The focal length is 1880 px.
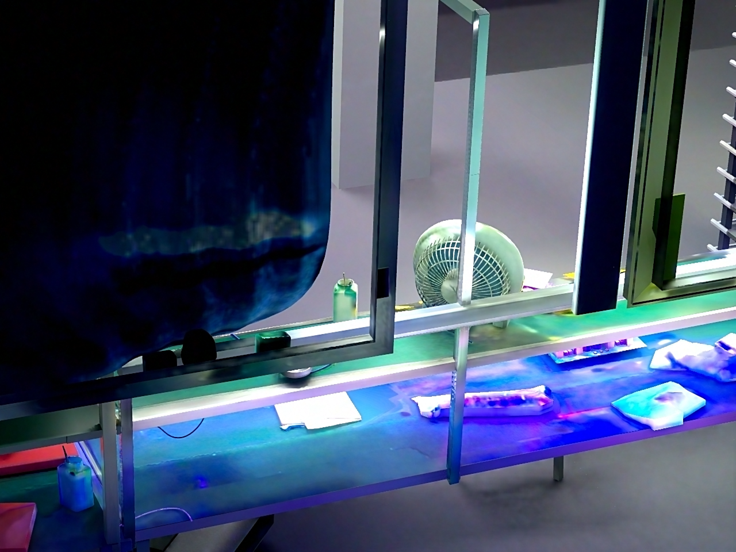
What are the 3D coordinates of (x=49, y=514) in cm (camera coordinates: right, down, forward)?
(-70.8, 53.1, 417.5)

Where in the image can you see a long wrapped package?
(540, 400)

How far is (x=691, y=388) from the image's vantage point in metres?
4.759

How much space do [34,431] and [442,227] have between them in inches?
40.82

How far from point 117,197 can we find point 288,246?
1.327ft

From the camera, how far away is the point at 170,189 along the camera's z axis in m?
3.699

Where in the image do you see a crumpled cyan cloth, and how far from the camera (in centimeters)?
[661,404], 458.8 centimeters

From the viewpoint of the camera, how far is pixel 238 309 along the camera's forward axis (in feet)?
12.847

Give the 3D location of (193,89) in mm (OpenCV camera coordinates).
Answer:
(-336, -358, 3618)

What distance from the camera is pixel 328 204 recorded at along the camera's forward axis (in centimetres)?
387.6

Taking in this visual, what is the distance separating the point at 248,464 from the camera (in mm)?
4383

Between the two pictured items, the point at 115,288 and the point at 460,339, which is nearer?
the point at 115,288

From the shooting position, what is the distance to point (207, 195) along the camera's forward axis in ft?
12.323

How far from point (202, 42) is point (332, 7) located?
0.273 meters

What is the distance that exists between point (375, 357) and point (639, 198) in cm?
69.5

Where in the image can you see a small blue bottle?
(68, 476)

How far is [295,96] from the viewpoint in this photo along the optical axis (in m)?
3.729

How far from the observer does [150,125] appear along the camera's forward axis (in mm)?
3640

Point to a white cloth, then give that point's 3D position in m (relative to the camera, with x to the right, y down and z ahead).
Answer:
(686,356), at (0.821, 0.208, 4.847)

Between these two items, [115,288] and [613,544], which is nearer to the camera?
[115,288]

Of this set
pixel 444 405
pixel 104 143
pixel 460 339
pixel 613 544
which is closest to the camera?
pixel 104 143
